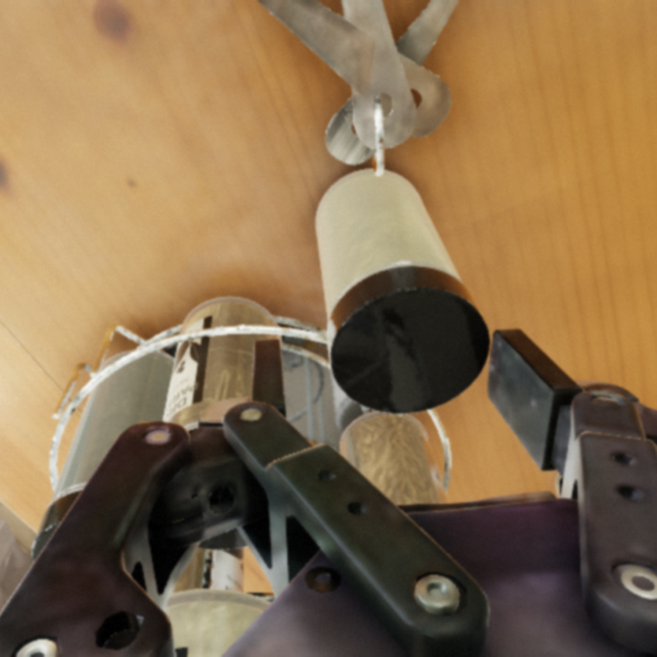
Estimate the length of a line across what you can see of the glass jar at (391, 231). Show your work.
Real span ≈ 4.0 cm
Opposite edges: (319, 251), (432, 221)
Span in the image = √((432 - 319)² + (251 - 221)²) = 117 px
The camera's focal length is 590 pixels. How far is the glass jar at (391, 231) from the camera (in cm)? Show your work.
Depth = focal length · real span / span in the image = 590 · 4.0 / 117 = 20.2 cm
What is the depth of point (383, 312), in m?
0.158
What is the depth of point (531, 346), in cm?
15.3
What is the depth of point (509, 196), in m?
0.237
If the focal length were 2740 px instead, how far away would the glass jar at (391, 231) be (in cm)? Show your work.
Depth = focal length · real span / span in the image = 2740 · 4.0 / 117 = 93.7 cm
